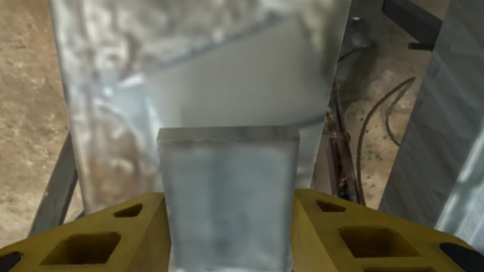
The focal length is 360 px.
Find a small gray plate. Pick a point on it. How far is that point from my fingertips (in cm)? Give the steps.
Where the fingertips would meet: at (229, 206), depth ≈ 9.4 cm
Small gray plate: at (205, 182), depth ≈ 8.4 cm
Forward = object depth - fingertip depth = 8.4 - 9.4 = -1.0 cm
Right of the fingertips ≈ -0.6 cm
Down from the fingertips ≈ -0.9 cm
Distance = √(forward² + right² + down²) = √((-1.0)² + (-0.6)² + (-0.9)²) = 1.5 cm
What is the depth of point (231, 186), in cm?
8.5
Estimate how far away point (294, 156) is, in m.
0.081
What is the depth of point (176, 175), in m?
0.083
